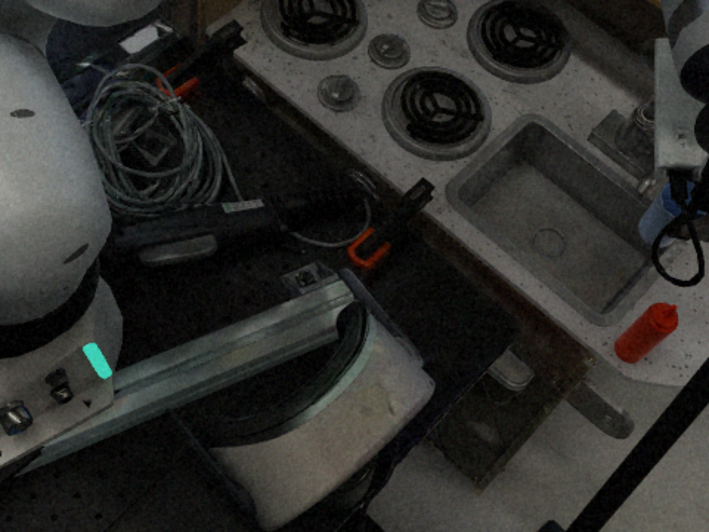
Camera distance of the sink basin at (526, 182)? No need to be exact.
53 inches

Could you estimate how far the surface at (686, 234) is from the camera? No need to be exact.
39 inches

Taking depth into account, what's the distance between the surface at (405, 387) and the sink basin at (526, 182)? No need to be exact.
24 inches

